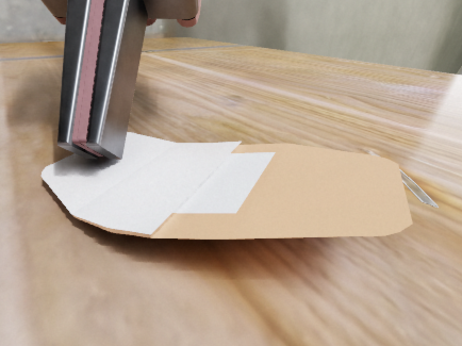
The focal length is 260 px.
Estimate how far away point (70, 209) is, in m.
0.070
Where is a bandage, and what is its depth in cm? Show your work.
Location: (125, 194)
Edges: (42, 178), (407, 204)
Apparent size = √((407 − 42)² + (204 − 178)²) = 366 px
True size ≈ 9.7 cm
Depth = focal length × true size ÷ apparent size = 260 × 9.7 ÷ 366 = 6.9 cm
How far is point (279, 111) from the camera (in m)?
0.155
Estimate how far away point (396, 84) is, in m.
0.223
